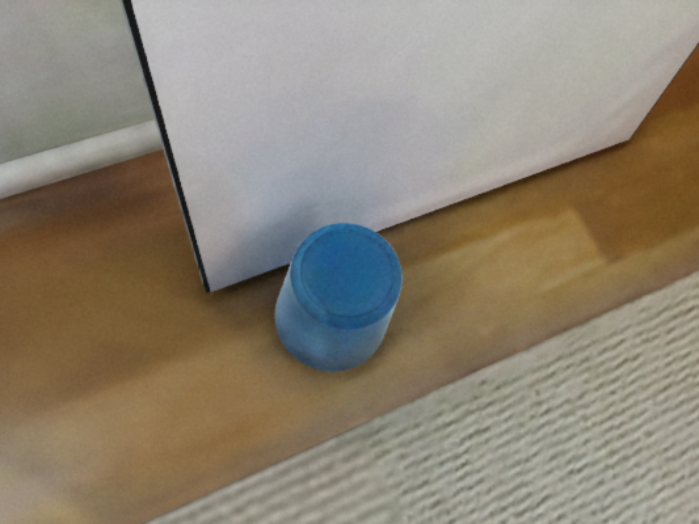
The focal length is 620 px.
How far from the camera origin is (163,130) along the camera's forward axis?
0.839 feet

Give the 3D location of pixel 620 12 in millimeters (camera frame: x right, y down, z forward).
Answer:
(145, -133, 332)

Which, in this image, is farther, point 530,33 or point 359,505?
point 359,505

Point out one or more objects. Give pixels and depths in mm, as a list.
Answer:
- blue cylinder (337,311): 323 mm

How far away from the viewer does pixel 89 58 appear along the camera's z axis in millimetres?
356

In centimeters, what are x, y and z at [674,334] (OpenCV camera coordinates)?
(22.5, 5.0, 43.1)

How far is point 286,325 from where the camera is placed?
36.9 cm

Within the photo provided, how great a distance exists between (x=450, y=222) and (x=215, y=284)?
0.174 meters

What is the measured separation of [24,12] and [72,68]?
0.048 metres

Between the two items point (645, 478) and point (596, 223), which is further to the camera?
point (596, 223)

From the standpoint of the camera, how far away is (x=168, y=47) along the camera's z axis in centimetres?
22.2

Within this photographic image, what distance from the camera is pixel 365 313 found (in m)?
0.324

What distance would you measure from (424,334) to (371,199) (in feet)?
0.328

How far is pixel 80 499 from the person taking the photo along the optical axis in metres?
0.352

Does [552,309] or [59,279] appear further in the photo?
[552,309]

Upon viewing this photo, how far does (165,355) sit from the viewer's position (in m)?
0.387

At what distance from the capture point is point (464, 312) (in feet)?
1.390
